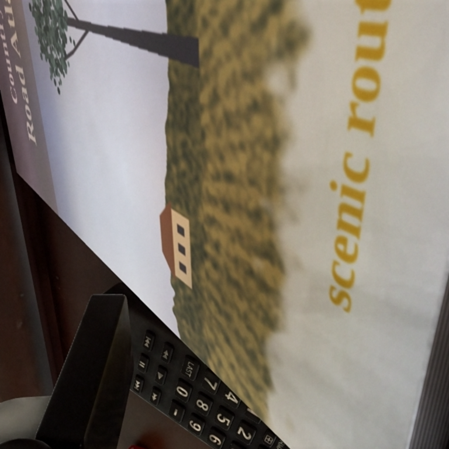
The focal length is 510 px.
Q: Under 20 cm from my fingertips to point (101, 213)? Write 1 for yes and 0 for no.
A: 1
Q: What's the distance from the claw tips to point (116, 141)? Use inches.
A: 2.3 in
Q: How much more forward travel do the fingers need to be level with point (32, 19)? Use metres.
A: 0.082 m
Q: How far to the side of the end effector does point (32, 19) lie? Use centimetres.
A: 7.0 cm to the left
